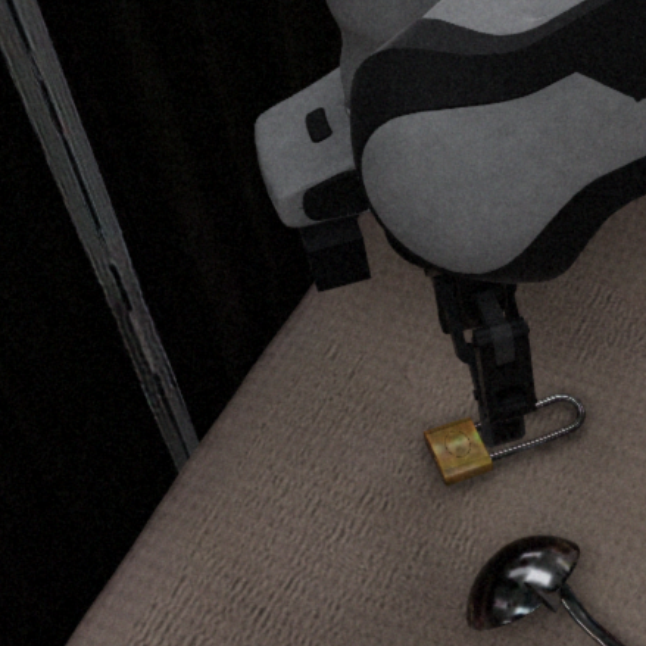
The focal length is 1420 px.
Query: How much extra distance from the camera does the point at (315, 24) have compared with the point at (612, 426)?
a: 0.14 m
b: 0.26 m
Result: a
Query: What depth would a depth sensor at the camera report for the point at (537, 78)?
a: 0.43 m
b: 0.11 m
c: 0.22 m
d: 0.86 m
Result: a
Query: For the log: distance between the silver ladle at (534, 564) and the brass padlock at (459, 439)?
a: 1.00 m
b: 0.12 m
c: 0.49 m
d: 0.24 m
Result: b
Query: I'd like to know the distance between the point at (292, 576) and the point at (406, 477).
a: 0.10 m
b: 0.15 m
Result: a
Query: What's the range from the camera to the brass padlock at (459, 439)?
a: 1.29 m
b: 0.88 m
Result: b
Query: What distance is the point at (587, 587) from the camera at?
a: 0.39 m
b: 1.71 m
c: 0.82 m
Result: c
